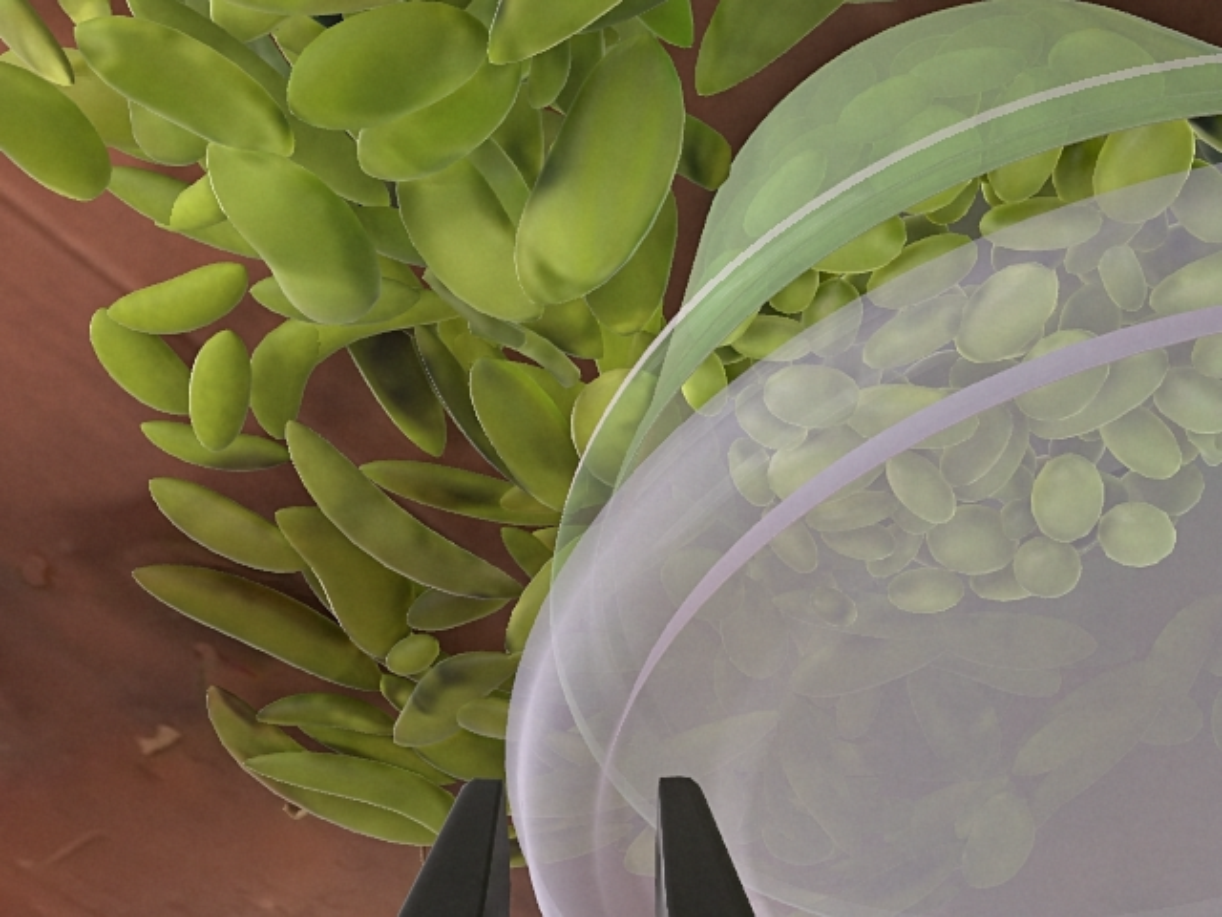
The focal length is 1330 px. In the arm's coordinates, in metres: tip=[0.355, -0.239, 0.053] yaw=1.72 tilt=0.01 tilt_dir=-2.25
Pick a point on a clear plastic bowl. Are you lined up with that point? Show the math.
Clear plastic bowl: pixel (1028, 56)
Going straight down, the gripper lands at: (586, 651)
Error right in the image ≈ 0.044 m
Error up in the image ≈ 0.048 m
Image right, in the arm's axes = (cos(yaw), sin(yaw)) = (cos(1.72), sin(1.72)) = (-0.149, 0.989)
Image up, in the arm's axes = (-sin(yaw), cos(yaw)) = (-0.989, -0.149)
Move = error right × image right + error up × image up = 0.044 × (-0.149, 0.989) + 0.048 × (-0.989, -0.149) = (-0.054, 0.036) m
Target = tip + move = (0.355, -0.239) + (-0.054, 0.036) = (0.301, -0.203) m
Length of the move = √((-0.054)² + 0.036²) = 0.065 m
Lined up (within 0.02 m)? 0.065 ≥ 0.02, so no
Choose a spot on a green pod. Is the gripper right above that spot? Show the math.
Green pod: pixel (386, 526)
Going straight down, the gripper lands at: (586, 651)
Error right in the image ≈ -0.029 m
Error up in the image ≈ -0.027 m, after correcting for the viewing angle (in raw pixels, the point is above the landing spot)
Image right, in the arm's axes = (cos(yaw), sin(yaw)) = (cos(1.72), sin(1.72)) = (-0.149, 0.989)
Image up, in the arm's axes = (-sin(yaw), cos(yaw)) = (-0.989, -0.149)
Move = error right × image right + error up × image up = -0.029 × (-0.149, 0.989) + (-0.027) × (-0.989, -0.149) = (0.031, -0.025) m
Target = tip + move = (0.355, -0.239) + (0.031, -0.025) = (0.386, -0.264) m
Length of the move = √(0.031² + (-0.025)²) = 0.040 m
Lined up (within 0.02 m)? 0.040 ≥ 0.02, so no
